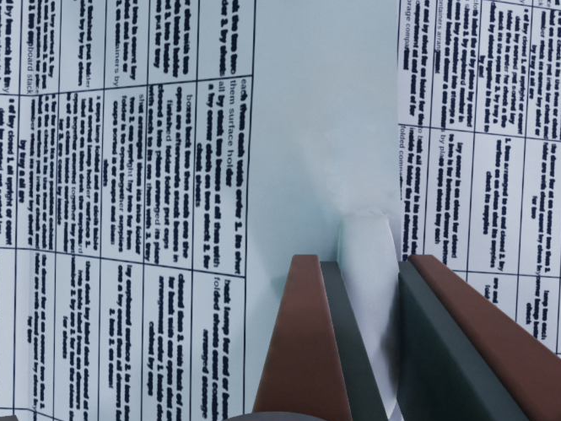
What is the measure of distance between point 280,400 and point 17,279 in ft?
0.47

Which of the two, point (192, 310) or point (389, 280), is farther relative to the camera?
point (192, 310)

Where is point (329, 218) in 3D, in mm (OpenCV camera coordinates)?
(8, 1, 110)

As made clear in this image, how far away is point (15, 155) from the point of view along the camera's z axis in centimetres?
17.8

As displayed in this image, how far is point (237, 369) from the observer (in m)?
0.14

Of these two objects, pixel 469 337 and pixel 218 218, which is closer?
pixel 469 337

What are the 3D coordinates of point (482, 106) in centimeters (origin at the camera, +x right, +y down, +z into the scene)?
(6.4, -3.3, 20.5)

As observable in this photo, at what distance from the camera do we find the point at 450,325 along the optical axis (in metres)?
0.07

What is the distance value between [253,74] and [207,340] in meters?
0.06

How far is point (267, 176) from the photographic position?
12.9cm

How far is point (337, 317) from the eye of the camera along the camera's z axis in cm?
7.7

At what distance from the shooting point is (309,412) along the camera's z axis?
5.2 centimetres

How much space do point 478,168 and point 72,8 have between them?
5.04 inches

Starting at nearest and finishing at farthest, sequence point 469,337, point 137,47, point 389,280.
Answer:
point 469,337 → point 389,280 → point 137,47

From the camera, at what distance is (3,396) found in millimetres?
178

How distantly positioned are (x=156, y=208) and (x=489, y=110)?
114 millimetres

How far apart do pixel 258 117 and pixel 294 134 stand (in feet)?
0.04

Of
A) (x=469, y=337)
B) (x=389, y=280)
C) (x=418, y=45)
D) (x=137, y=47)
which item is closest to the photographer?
(x=469, y=337)

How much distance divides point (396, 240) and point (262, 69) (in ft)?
0.16

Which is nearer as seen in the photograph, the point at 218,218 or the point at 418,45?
the point at 218,218

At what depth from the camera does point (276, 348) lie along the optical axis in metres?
0.07

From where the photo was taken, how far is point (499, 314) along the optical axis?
7.5 centimetres

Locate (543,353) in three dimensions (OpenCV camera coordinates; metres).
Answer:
(0.026, 0.014, 0.064)
